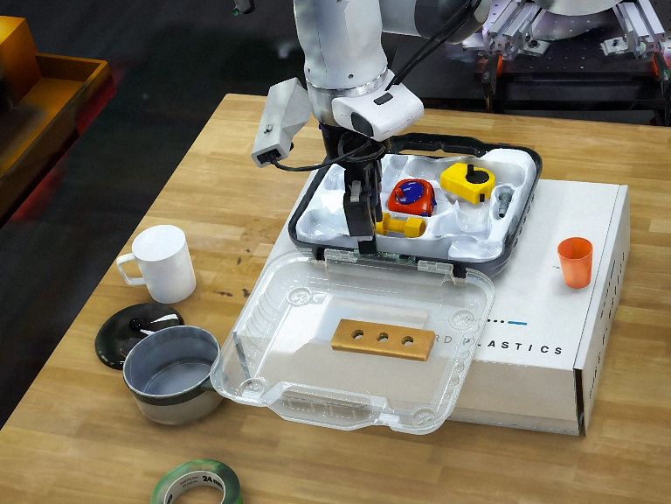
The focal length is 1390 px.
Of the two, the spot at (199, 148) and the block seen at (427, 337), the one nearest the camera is the block seen at (427, 337).
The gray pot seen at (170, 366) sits 1.80 m from the camera.
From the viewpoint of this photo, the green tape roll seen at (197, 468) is 1.64 m away.
